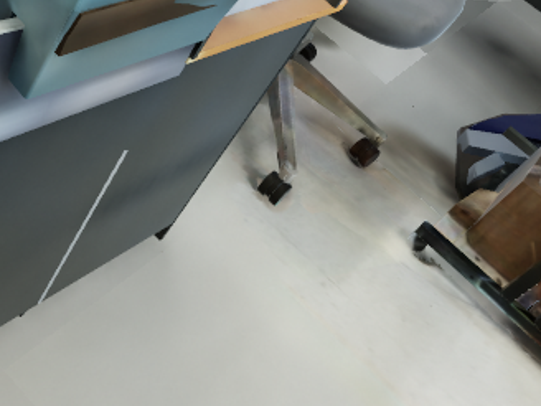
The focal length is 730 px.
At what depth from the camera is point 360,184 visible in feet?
6.148

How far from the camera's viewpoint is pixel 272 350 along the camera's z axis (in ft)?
4.455

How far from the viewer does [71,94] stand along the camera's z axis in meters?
0.630

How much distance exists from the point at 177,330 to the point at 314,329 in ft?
0.993

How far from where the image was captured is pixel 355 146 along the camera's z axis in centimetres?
189.8

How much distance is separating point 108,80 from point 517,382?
51.12 inches

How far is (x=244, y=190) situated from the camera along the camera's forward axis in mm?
1618

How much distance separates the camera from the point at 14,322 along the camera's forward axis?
3.615ft

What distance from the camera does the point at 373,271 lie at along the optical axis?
166.8cm

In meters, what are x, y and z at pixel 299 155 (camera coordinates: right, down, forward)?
(0.065, -0.116, 1.818)

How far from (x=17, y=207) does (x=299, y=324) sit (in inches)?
31.09

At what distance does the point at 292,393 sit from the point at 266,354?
0.080 metres

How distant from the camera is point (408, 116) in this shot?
2.251m

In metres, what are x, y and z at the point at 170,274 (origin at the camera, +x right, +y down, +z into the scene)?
(-0.185, 0.131, 1.342)

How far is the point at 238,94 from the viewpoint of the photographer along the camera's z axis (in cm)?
105.7

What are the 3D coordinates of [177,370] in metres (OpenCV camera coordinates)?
(-0.156, 0.275, 1.215)
